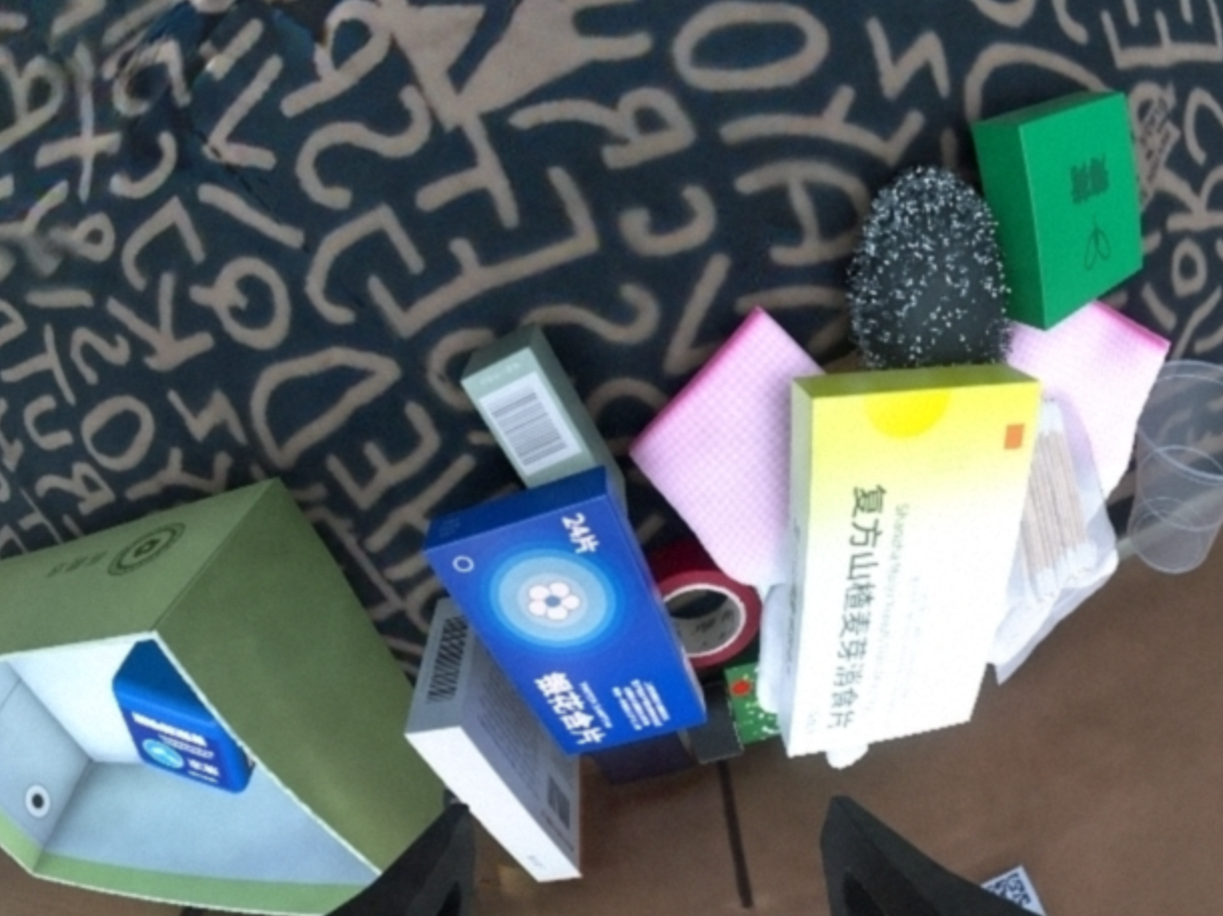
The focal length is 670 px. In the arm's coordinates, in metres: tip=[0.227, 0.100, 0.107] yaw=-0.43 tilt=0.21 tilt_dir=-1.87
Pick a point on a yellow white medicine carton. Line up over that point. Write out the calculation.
Yellow white medicine carton: at (887, 634)
Spot straight below the gripper: (629, 564)
Gap right in the image ~ 0.072 m
Gap up in the image ~ -0.013 m
Image right, in the arm's axes = (cos(yaw), sin(yaw)) = (cos(-0.43), sin(-0.43)) = (0.909, -0.417)
Image up, in the arm's axes = (-sin(yaw), cos(yaw)) = (0.417, 0.909)
Move = gap right * image right + gap up * image up = 0.072 * (0.909, -0.417) + (-0.013) * (0.417, 0.909) = (0.060, -0.042) m
New position = tip + move = (0.227, 0.100) + (0.060, -0.042) = (0.287, 0.058) m
Distance to move = sqrt(0.060**2 + (-0.042)**2) = 0.073 m
Lined up to begin with (within 0.02 m)? 0.073 >= 0.02, so no
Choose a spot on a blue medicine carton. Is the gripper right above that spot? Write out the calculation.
Blue medicine carton: at (584, 578)
Spot straight below the gripper: (629, 564)
Gap right in the image ~ -0.013 m
Gap up in the image ~ -0.005 m
Image right, in the arm's axes = (cos(yaw), sin(yaw)) = (cos(-0.43), sin(-0.43)) = (0.909, -0.417)
Image up, in the arm's axes = (-sin(yaw), cos(yaw)) = (0.417, 0.909)
Move = gap right * image right + gap up * image up = -0.013 * (0.909, -0.417) + (-0.005) * (0.417, 0.909) = (-0.014, 0.001) m
New position = tip + move = (0.227, 0.100) + (-0.014, 0.001) = (0.213, 0.101) m
Distance to move = sqrt((-0.014)**2 + 0.001**2) = 0.014 m
Lined up (within 0.02 m)? 0.014 < 0.02, so yes
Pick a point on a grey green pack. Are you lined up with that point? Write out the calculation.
Grey green pack: at (532, 403)
Spot straight below the gripper: (629, 564)
Gap right in the image ~ -0.026 m
Gap up in the image ~ 0.042 m
Image right, in the arm's axes = (cos(yaw), sin(yaw)) = (cos(-0.43), sin(-0.43)) = (0.909, -0.417)
Image up, in the arm's axes = (-sin(yaw), cos(yaw)) = (0.417, 0.909)
Move = gap right * image right + gap up * image up = -0.026 * (0.909, -0.417) + 0.042 * (0.417, 0.909) = (-0.006, 0.049) m
New position = tip + move = (0.227, 0.100) + (-0.006, 0.049) = (0.221, 0.149) m
Distance to move = sqrt((-0.006)**2 + 0.049**2) = 0.049 m
Lined up (within 0.02 m)? 0.049 >= 0.02, so no
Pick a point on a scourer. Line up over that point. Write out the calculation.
Scourer: at (921, 279)
Spot straight below the gripper: (629, 564)
Gap right in the image ~ 0.076 m
Gap up in the image ~ 0.079 m
Image right, in the arm's axes = (cos(yaw), sin(yaw)) = (cos(-0.43), sin(-0.43)) = (0.909, -0.417)
Image up, in the arm's axes = (-sin(yaw), cos(yaw)) = (0.417, 0.909)
Move = gap right * image right + gap up * image up = 0.076 * (0.909, -0.417) + 0.079 * (0.417, 0.909) = (0.102, 0.040) m
New position = tip + move = (0.227, 0.100) + (0.102, 0.040) = (0.329, 0.140) m
Distance to move = sqrt(0.102**2 + 0.040**2) = 0.110 m
Lined up to begin with (within 0.02 m)? 0.110 >= 0.02, so no
